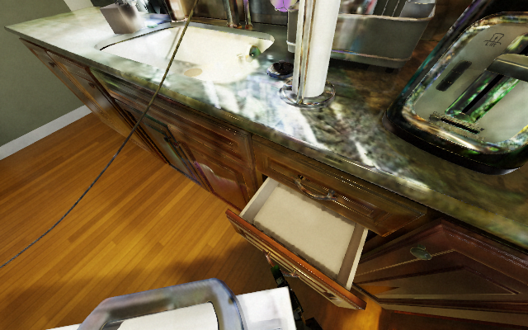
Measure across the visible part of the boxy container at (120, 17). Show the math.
Real size ~ 15.2 cm
Edges: (109, 24), (136, 9)
Apparent size = sqrt((136 - 109)**2 + (24 - 9)**2) = 31 px
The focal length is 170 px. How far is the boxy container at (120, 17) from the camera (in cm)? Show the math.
Depth = focal length * real size / apparent size = 170 * 15.2 / 31 = 83.4 cm
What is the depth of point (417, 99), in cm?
26.1
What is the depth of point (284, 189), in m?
0.642
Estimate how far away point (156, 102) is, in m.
0.589
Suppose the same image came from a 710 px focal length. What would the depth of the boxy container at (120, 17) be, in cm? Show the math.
Depth = focal length * real size / apparent size = 710 * 15.2 / 31 = 348.1 cm
